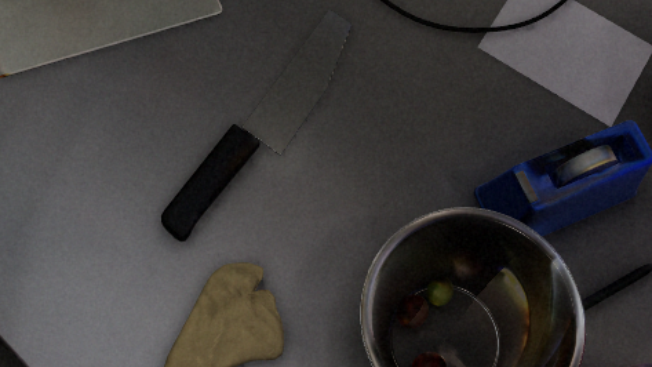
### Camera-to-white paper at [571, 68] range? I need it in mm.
Approximately 928 mm.

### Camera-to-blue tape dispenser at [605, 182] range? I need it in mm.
Approximately 804 mm.

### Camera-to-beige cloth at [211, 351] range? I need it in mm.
Approximately 787 mm.

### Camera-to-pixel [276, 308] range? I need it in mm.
Approximately 813 mm.

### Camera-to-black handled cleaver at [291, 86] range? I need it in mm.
Approximately 888 mm.

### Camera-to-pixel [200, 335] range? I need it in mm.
Approximately 790 mm.

